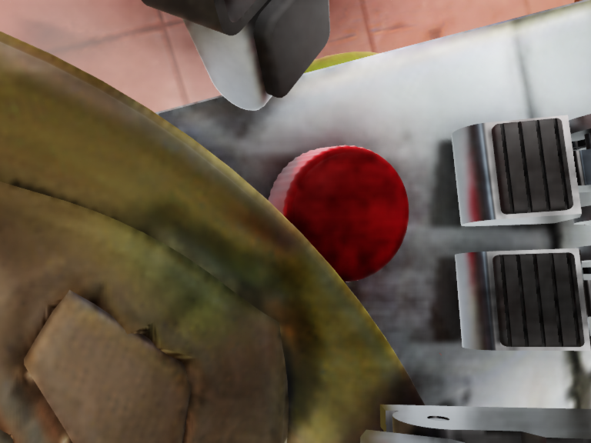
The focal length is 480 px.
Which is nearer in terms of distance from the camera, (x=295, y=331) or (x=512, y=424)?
(x=512, y=424)

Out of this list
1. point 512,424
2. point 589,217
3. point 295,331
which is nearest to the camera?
point 512,424

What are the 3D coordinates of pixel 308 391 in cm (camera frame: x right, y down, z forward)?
(0.2, 3.4, 9.7)

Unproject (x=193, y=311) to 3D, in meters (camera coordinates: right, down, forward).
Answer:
(-0.018, 0.016, 0.084)

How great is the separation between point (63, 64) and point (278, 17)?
3.5 centimetres

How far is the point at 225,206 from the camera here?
85 mm

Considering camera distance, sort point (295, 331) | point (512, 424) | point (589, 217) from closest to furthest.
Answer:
1. point (512, 424)
2. point (295, 331)
3. point (589, 217)

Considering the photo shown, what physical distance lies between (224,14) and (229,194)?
29mm

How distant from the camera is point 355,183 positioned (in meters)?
0.104

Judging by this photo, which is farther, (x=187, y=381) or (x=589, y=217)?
(x=589, y=217)

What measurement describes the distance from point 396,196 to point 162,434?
0.067 meters

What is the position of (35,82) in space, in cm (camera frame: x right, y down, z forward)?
(-4.0, -2.2, 7.2)

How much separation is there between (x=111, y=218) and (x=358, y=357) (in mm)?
54

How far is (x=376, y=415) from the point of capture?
101 mm

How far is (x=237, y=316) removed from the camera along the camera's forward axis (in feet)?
0.289

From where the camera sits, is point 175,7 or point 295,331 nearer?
point 175,7

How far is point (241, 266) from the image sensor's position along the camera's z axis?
8.8 centimetres

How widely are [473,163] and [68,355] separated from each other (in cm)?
9.4

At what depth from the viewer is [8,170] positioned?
75 mm

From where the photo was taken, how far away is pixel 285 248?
0.292 feet

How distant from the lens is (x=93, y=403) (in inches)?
2.82

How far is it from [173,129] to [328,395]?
60 millimetres

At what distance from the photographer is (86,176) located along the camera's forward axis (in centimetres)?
7.8
